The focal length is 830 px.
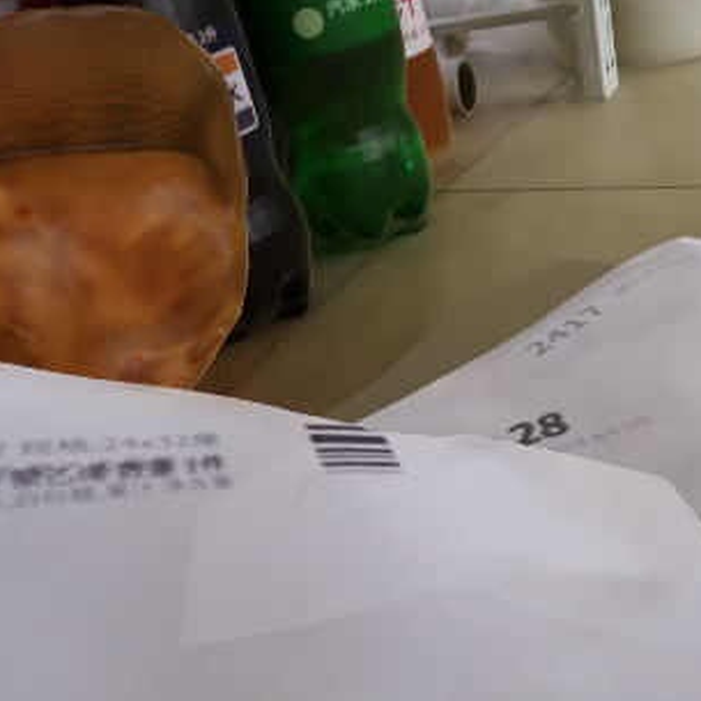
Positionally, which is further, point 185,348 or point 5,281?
point 185,348

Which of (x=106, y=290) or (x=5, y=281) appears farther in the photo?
(x=106, y=290)

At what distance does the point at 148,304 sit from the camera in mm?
410

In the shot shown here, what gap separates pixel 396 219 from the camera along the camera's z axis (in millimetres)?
653

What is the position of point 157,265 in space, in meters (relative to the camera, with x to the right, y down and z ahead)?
(-0.092, -0.042, 0.403)

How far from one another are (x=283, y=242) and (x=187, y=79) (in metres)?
0.15

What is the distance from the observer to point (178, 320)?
1.368ft

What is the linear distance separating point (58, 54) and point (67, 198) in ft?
0.21

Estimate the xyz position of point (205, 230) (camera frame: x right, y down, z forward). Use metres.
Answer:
(-0.070, -0.059, 0.405)

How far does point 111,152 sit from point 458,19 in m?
0.52

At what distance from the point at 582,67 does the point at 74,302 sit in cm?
57.9

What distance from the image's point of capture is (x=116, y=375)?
41.0 centimetres

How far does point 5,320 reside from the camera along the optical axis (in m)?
0.37

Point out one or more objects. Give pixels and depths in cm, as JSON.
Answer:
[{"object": "green soda bottle", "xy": [339, 99], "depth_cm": 56.1}]

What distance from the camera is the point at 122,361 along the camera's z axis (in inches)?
16.20

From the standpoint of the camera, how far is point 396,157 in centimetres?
59.3

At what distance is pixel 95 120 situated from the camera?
40.4 cm
